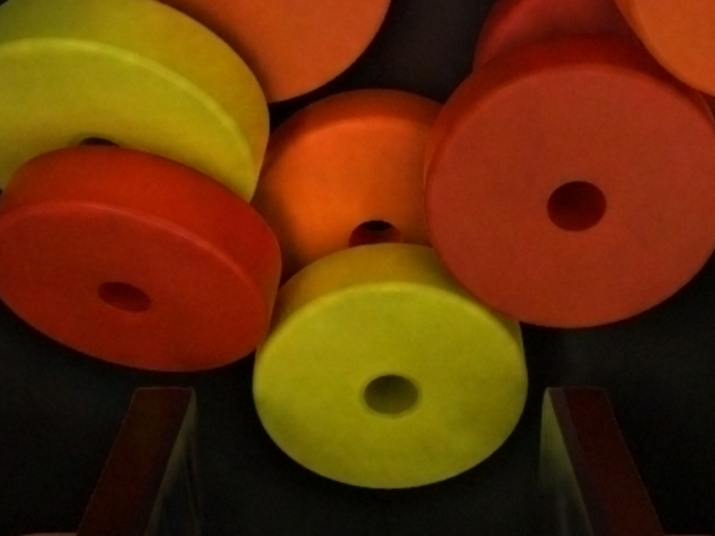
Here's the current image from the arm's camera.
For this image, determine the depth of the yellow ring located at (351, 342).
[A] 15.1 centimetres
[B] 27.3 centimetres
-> A
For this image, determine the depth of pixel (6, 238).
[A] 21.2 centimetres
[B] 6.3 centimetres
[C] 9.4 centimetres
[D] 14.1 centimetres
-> D
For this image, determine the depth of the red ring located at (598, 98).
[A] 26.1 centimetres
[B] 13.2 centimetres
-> B
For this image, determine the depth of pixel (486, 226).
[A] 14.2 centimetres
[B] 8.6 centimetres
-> A
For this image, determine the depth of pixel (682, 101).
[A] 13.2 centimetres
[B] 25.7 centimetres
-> A
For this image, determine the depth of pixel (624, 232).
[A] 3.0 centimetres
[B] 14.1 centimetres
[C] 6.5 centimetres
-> B
